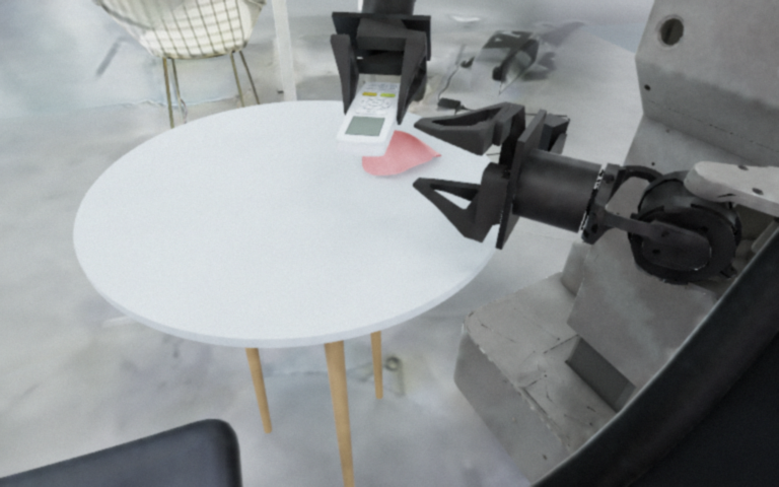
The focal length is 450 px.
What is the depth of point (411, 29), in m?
0.454
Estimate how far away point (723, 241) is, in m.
0.297
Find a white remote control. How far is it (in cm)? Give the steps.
Location: (372, 120)
Edges: (345, 116), (396, 121)
Span in the image = √((396 - 345)² + (121 - 116)²) = 51 px
True span ≈ 5.2 cm
Distance from the camera = focal length · true span / span in the image = 450 · 5.2 / 51 = 45.9 cm
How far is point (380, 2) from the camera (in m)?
0.465
